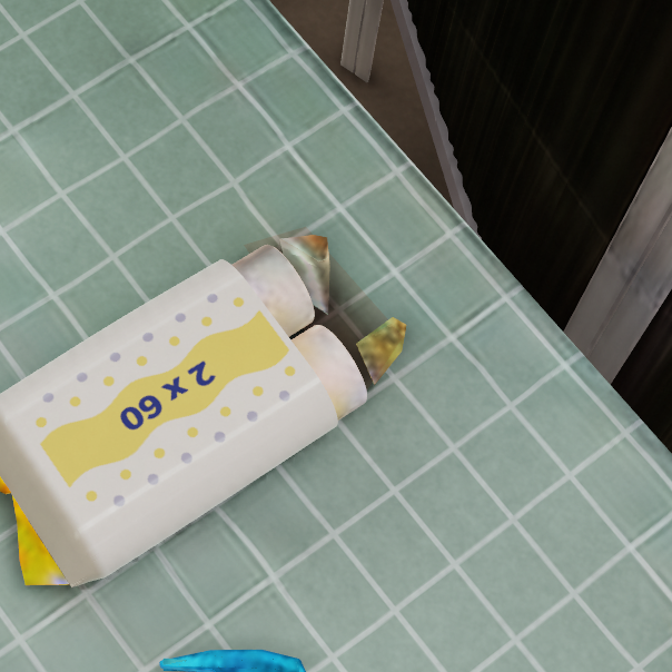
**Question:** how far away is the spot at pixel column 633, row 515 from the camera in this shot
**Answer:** 84.0 centimetres.

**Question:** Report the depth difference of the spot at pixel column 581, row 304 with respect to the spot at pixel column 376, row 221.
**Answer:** 30.8 centimetres.

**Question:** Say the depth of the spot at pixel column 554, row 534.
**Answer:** 83.3 centimetres.

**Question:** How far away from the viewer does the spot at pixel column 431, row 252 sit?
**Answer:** 89.0 centimetres.

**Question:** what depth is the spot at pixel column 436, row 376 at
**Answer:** 86.3 centimetres.

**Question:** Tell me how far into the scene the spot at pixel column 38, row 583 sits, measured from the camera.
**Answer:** 79.0 centimetres.

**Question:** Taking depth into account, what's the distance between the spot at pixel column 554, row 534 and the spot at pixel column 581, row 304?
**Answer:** 39.5 centimetres.

